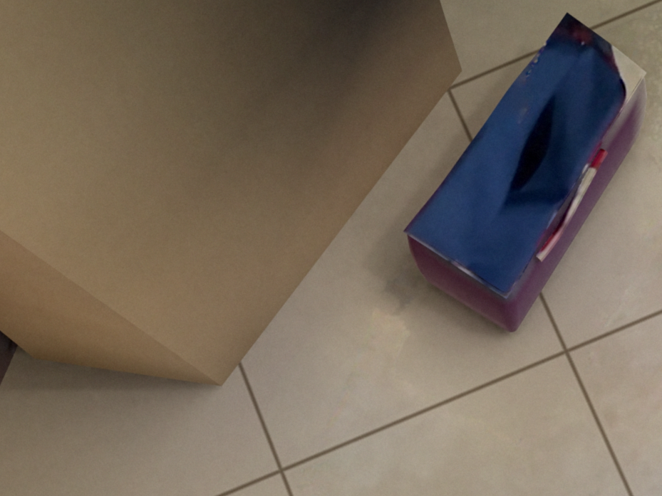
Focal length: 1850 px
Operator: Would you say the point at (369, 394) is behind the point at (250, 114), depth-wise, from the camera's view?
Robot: yes
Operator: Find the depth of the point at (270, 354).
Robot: 8.3 ft
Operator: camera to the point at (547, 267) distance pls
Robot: 7.8 ft
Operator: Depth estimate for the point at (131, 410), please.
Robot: 8.3 ft
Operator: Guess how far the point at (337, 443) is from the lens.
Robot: 8.1 ft
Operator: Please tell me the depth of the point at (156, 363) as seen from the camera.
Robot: 8.0 ft
